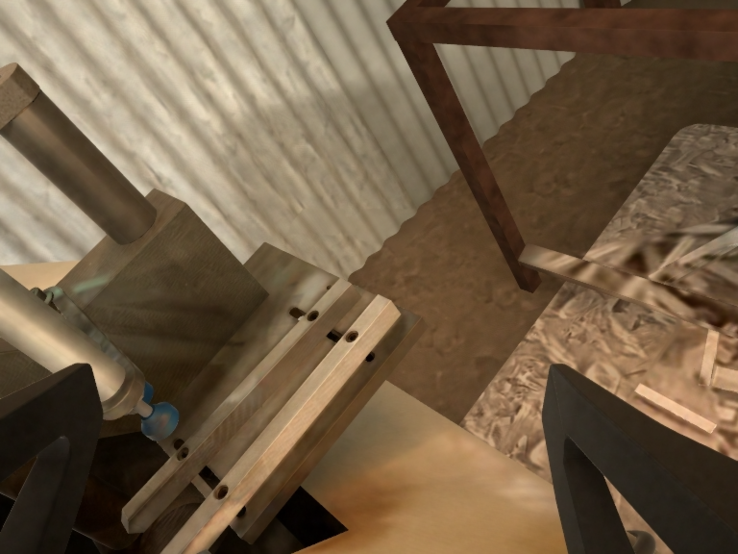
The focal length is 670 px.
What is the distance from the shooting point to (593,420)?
106mm

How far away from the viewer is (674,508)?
0.266 feet

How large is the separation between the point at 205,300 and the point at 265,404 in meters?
0.112

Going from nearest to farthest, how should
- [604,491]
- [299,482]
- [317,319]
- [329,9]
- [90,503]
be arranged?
[604,491]
[299,482]
[317,319]
[90,503]
[329,9]

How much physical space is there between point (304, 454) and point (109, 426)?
186 mm

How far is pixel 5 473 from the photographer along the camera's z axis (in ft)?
0.331

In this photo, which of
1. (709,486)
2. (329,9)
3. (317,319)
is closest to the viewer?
(709,486)

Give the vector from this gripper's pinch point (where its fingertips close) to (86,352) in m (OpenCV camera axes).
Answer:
(-0.158, 0.023, 0.265)

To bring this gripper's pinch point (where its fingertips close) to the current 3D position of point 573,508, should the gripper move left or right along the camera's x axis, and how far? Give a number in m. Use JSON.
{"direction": "right", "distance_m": 0.045}

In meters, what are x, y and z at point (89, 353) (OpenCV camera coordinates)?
(-0.167, 0.046, 0.400)

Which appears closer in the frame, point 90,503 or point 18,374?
point 18,374

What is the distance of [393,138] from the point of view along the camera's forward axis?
2.042 metres

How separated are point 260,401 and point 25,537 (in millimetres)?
441

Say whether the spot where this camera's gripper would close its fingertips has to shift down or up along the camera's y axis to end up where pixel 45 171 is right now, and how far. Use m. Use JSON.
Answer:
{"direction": "up", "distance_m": 0.101}

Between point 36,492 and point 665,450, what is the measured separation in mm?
102

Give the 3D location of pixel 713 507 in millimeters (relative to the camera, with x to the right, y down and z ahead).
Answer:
(38, 25, 73)

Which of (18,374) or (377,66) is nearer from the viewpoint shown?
(18,374)

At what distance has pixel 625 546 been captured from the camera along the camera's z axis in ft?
0.364

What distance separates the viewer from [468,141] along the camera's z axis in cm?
144.2

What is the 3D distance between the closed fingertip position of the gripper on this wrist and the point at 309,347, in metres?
0.430

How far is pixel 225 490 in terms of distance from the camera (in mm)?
489

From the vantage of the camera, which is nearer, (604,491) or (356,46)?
(604,491)

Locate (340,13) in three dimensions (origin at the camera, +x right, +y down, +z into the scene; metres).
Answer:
(-0.076, -0.706, 1.799)

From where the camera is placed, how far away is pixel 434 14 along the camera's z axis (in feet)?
3.897

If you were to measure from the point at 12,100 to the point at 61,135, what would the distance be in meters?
0.040

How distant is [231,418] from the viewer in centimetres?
53.5

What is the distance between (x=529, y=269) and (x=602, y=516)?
1.667 metres
